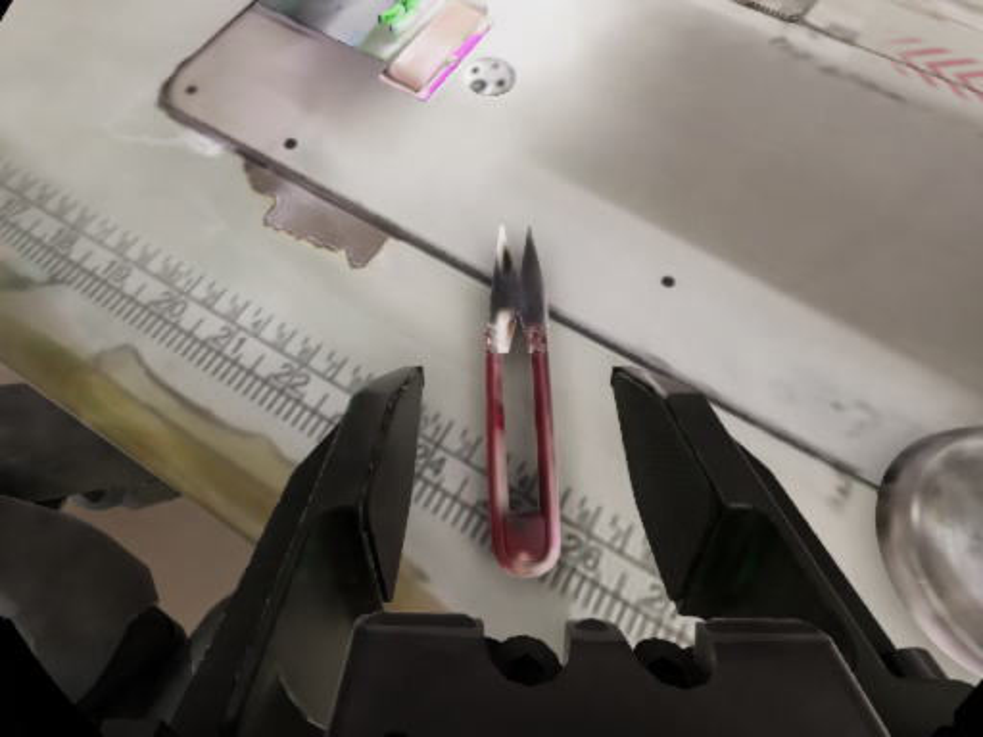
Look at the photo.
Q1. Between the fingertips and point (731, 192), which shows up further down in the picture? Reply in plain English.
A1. In the picture, the fingertips appear further down.

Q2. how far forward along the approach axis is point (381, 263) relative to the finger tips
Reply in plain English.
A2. Looks like 54 mm.

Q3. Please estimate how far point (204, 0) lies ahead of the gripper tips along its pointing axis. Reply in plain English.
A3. 158 mm or so.

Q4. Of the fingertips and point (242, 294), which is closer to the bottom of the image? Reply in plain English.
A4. The fingertips are closer to the bottom edge than point (242, 294).

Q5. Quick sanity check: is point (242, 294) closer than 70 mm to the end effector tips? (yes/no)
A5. no

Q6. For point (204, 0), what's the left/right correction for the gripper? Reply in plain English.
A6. Close to 136 mm left.

